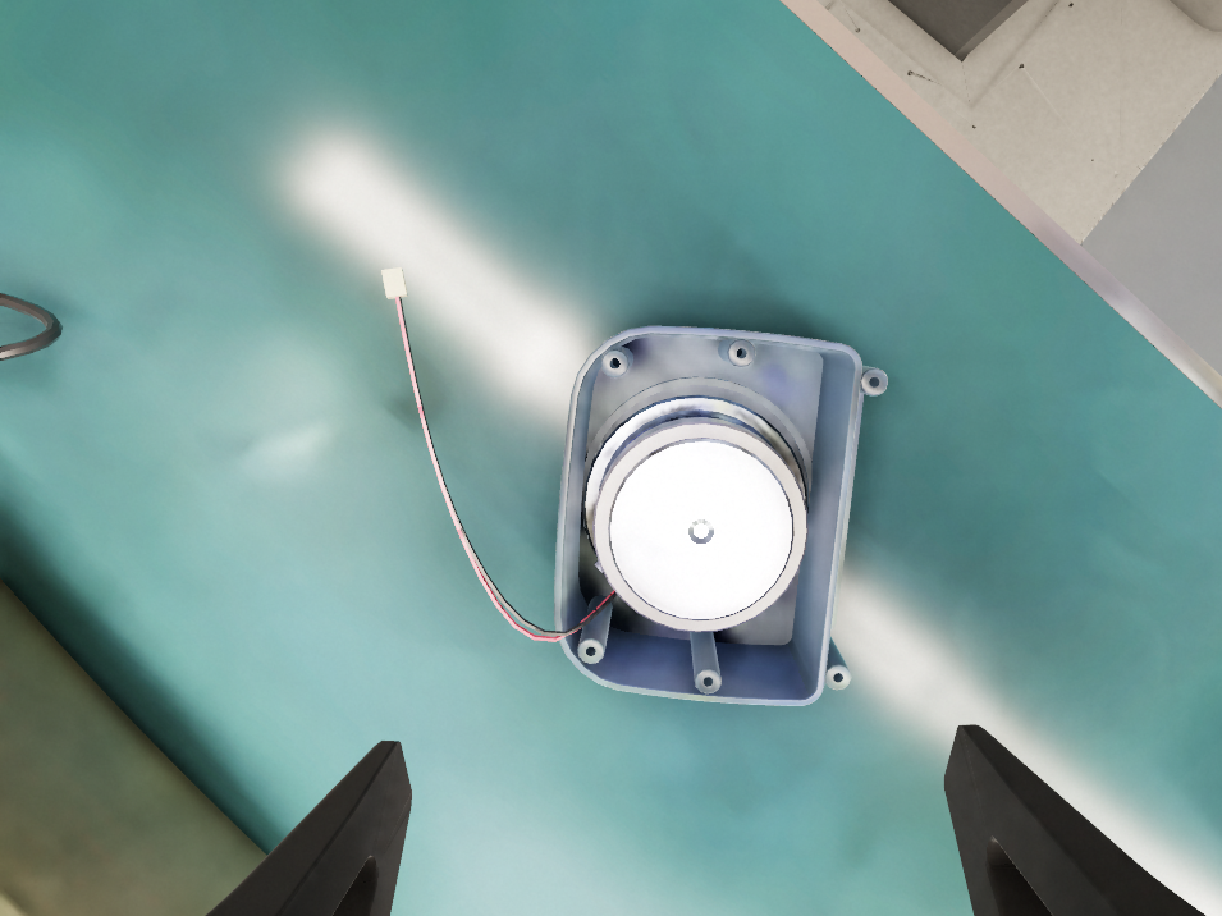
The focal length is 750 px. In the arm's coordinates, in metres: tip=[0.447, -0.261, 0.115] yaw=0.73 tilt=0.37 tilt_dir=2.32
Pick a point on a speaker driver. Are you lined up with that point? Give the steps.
Speaker driver: pixel (695, 522)
Going straight down, the gripper lands at: (671, 608)
Error right in the picture ≈ 0.004 m
Error up in the picture ≈ 0.026 m
Picture right, in the arm's axes = (cos(yaw), sin(yaw)) = (cos(0.73), sin(0.73)) = (0.745, 0.667)
Picture up, in the arm's axes = (-sin(yaw), cos(yaw)) = (-0.667, 0.745)
Move = error right * picture right + error up * picture up = 0.004 * (0.745, 0.667) + 0.026 * (-0.667, 0.745) = (-0.014, 0.022) m
Goal = tip + move = (0.447, -0.261) + (-0.014, 0.022) = (0.433, -0.239) m
Length of the move = sqrt((-0.014)^2 + 0.022^2) = 0.026 m
Lined up (within 0.02 m)? 0.026 >= 0.02, so no
